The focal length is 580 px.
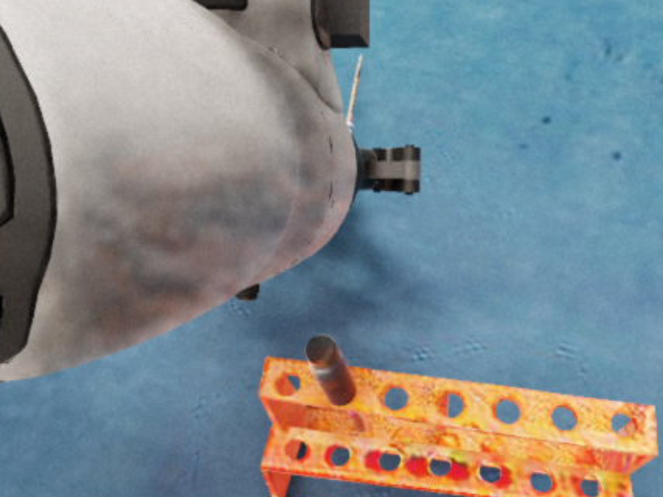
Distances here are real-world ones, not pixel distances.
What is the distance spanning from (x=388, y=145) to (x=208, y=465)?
0.871 feet

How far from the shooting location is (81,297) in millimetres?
93

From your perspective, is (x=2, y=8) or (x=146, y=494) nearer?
(x=2, y=8)

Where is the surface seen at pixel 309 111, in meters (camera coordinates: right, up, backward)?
(-0.006, 0.043, -0.187)

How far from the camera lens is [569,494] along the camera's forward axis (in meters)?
0.258

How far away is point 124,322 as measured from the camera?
107mm

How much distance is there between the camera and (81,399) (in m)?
0.392

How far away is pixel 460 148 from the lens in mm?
452

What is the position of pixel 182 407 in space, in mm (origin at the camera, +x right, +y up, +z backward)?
(-91, -99, -377)

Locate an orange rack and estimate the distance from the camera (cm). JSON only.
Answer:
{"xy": [393, 429], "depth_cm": 34.1}

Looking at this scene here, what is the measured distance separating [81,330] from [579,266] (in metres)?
0.350

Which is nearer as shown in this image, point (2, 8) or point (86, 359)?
point (2, 8)

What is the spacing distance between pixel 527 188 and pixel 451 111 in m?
0.099

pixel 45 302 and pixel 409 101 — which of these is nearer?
pixel 45 302

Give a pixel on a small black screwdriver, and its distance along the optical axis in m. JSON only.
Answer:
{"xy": [325, 359], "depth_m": 0.228}

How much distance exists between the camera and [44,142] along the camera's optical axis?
8.1 cm

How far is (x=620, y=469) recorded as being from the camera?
0.872 feet

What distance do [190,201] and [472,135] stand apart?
0.386 m

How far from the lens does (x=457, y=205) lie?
423 millimetres
